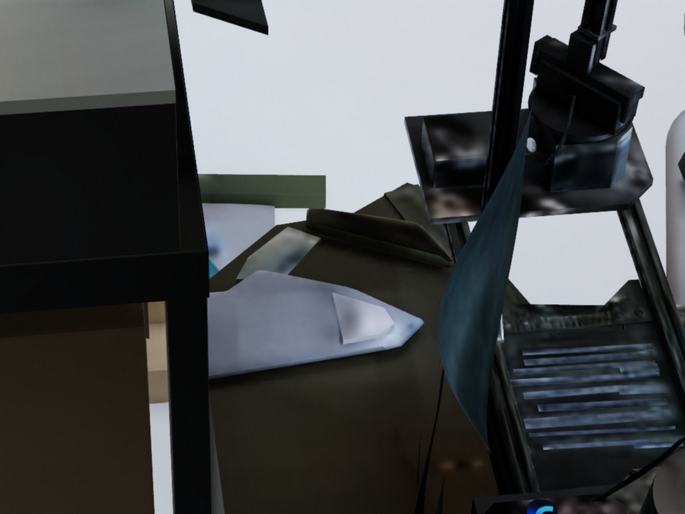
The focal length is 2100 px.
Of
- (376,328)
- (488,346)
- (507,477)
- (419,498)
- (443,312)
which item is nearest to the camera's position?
(443,312)

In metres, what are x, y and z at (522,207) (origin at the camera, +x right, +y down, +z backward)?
(0.174, -0.047, -2.032)

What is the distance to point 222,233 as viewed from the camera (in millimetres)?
3110

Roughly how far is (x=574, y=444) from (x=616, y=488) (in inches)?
6.42

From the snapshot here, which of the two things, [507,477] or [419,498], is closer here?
[507,477]

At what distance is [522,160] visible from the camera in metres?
1.593

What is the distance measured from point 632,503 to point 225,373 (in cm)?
60.3

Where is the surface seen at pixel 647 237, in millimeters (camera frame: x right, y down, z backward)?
(292, -19, -2019)

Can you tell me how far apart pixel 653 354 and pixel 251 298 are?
0.528 metres

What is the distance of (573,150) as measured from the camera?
6.613 ft

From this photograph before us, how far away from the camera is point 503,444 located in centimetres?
182.8

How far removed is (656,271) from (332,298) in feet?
1.425

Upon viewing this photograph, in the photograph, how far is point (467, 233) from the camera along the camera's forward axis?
2.015 metres

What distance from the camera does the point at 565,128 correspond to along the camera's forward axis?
197.2 centimetres

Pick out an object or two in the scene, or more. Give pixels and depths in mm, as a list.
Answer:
- plastic bag (238, 323): 2263 mm

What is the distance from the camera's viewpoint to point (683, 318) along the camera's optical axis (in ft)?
6.460

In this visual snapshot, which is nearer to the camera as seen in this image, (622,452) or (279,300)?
(622,452)

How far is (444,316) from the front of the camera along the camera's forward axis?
4.925 ft
